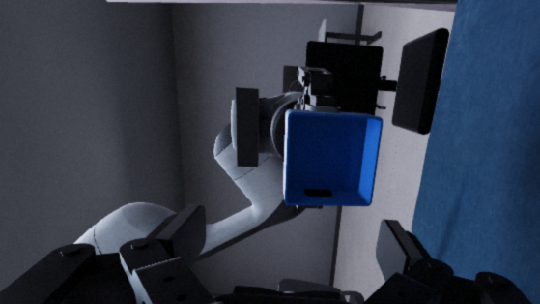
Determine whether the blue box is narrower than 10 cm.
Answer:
Yes
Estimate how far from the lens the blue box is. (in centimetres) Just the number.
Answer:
24.6
